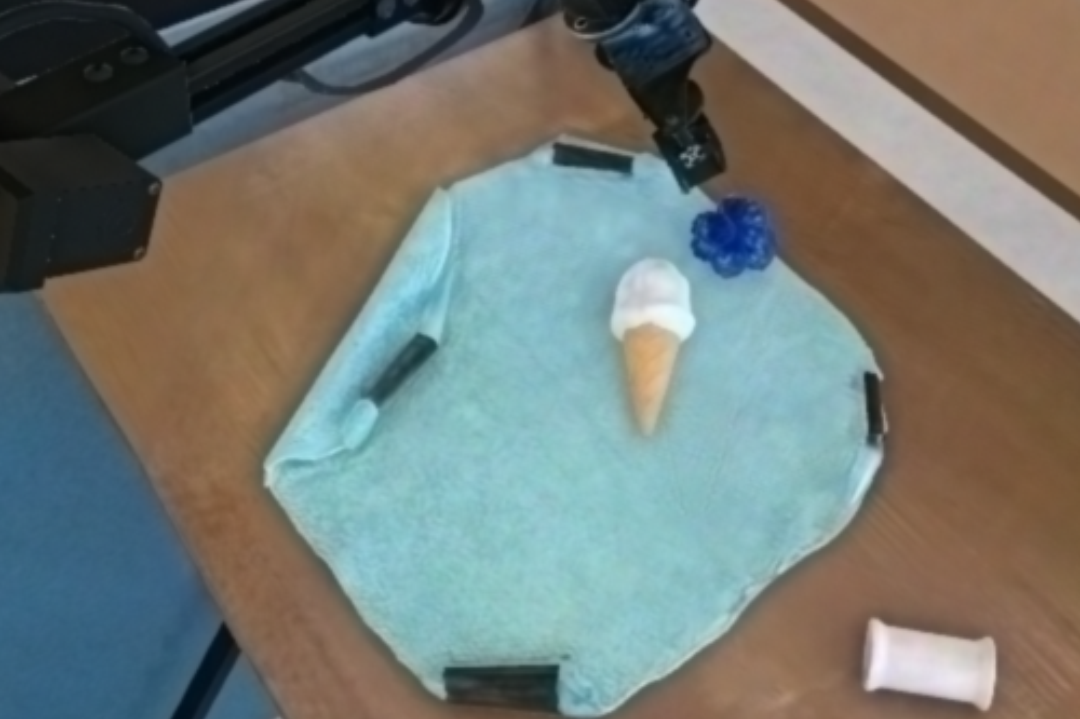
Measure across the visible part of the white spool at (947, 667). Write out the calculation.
Real size ≈ 5.6 cm
Edge pixels: (864, 653), (995, 675)
Apparent size = √((995 − 864)² + (675 − 653)²) = 133 px
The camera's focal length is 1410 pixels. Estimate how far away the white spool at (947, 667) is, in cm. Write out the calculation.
Depth = focal length × real size / apparent size = 1410 × 5.6 / 133 = 59.4 cm
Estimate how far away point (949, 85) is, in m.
0.691
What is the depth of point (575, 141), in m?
0.844
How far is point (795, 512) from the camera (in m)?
0.659
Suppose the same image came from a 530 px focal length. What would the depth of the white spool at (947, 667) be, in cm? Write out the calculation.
Depth = focal length × real size / apparent size = 530 × 5.6 / 133 = 22.3 cm
